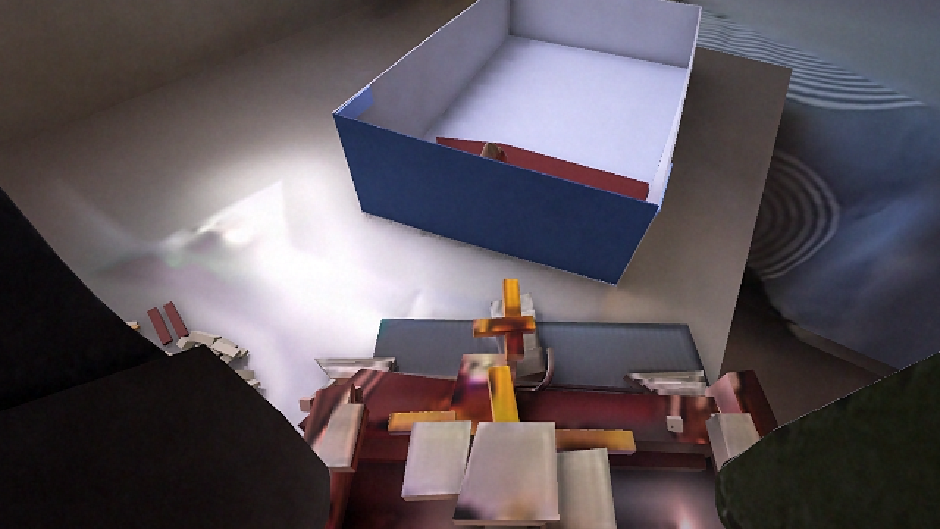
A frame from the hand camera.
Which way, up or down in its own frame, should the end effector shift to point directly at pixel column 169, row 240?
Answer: Up.
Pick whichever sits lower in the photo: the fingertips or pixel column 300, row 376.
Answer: The fingertips.
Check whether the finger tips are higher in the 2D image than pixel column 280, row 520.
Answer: Yes.
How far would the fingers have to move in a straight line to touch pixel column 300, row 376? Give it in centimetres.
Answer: 16.8 cm.
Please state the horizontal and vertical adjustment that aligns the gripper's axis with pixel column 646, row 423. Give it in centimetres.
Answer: Right by 6.8 cm, down by 2.9 cm.
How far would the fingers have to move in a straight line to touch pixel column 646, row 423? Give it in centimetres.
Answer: 11.1 cm.
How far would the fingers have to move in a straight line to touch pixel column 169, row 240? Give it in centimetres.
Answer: 31.0 cm.
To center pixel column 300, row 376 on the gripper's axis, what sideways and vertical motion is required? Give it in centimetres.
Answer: Left by 10.7 cm, down by 2.2 cm.
